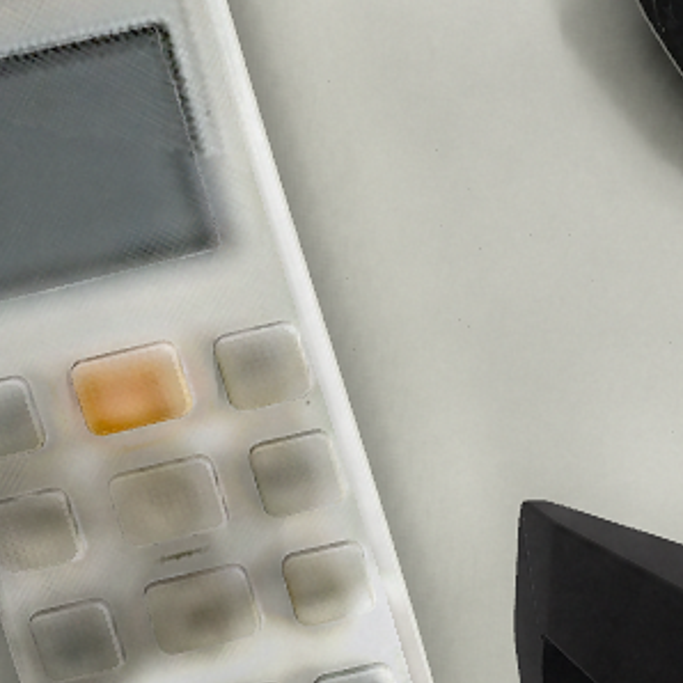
What's the remaining forward stroke to the white air conditioner remote located at (150, 331)? Report lengths in mm. 23 mm
What's the remaining forward stroke to pixel (234, 636)? Report lengths in mm. 18 mm
What's the remaining forward stroke to pixel (104, 397)? Report lengths in mm. 21 mm
Looking down from my wrist, is the white air conditioner remote located at (150, 331) off to my left? yes
